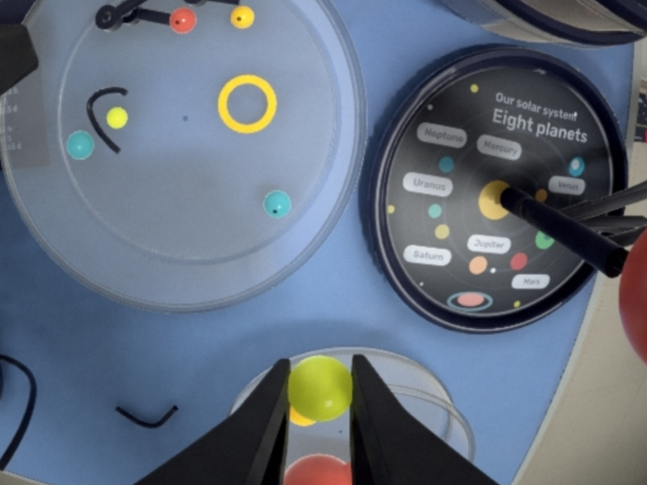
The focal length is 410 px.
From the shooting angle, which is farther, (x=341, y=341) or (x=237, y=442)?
(x=341, y=341)

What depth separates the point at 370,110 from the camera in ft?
0.481

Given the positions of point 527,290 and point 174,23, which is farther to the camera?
point 527,290

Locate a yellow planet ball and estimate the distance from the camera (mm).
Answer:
(322, 391), 98 mm

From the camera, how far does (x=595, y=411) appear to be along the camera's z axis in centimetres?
130.0

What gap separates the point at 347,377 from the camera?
10.3 centimetres

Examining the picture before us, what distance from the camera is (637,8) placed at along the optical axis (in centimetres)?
6.0

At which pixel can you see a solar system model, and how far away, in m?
[470,165], 0.154 m

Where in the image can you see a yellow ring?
[258, 82]

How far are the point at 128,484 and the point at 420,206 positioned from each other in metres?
0.248

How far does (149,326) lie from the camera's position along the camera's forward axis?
17.4 cm

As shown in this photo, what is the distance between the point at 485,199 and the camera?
0.159 metres

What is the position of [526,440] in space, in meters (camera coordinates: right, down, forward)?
(0.129, 0.129, 0.221)

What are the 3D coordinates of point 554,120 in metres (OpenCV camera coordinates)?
(0.097, -0.050, 0.148)

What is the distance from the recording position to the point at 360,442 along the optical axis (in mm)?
93

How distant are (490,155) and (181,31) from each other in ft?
0.412

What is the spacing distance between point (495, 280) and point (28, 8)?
0.767 ft

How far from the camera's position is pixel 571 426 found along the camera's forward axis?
1.314 m

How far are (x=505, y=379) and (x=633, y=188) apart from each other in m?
0.120
